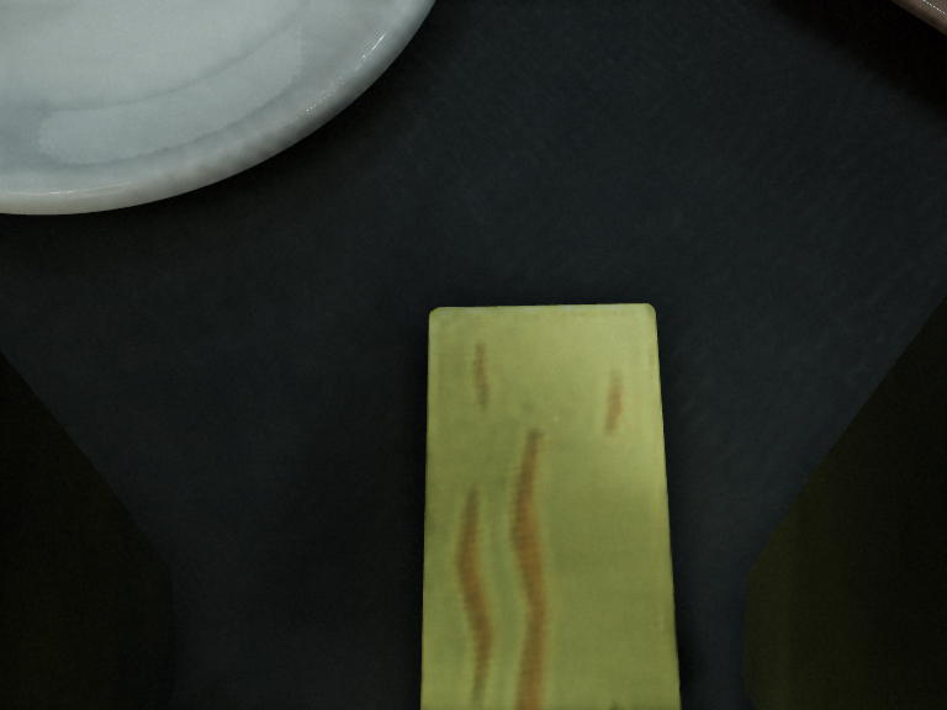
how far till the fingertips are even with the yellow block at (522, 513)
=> Roughly 8 mm
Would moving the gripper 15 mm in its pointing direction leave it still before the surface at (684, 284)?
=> Yes
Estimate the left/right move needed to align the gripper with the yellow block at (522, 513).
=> Right 6 mm
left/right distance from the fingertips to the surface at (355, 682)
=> Left 11 mm
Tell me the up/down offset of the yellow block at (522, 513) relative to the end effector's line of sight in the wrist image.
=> Up 8 mm
